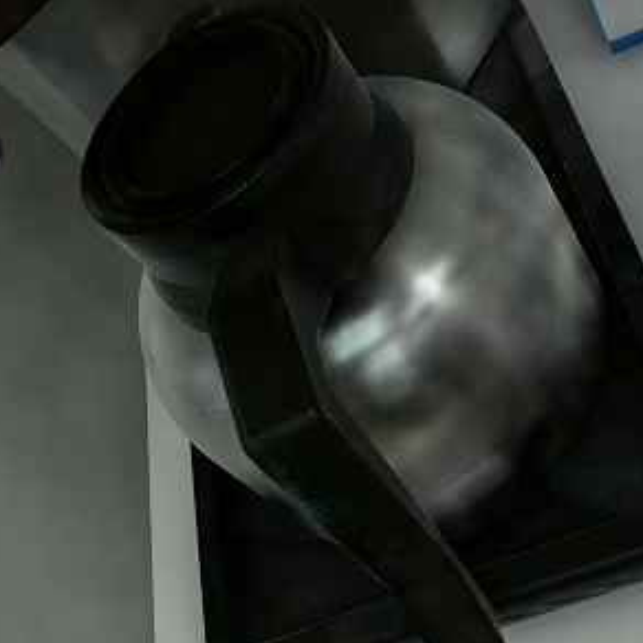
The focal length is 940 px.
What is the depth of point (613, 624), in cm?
33.0
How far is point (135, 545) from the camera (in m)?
0.46
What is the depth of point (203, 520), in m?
0.42
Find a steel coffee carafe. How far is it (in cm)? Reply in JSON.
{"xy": [430, 291], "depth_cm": 28.3}
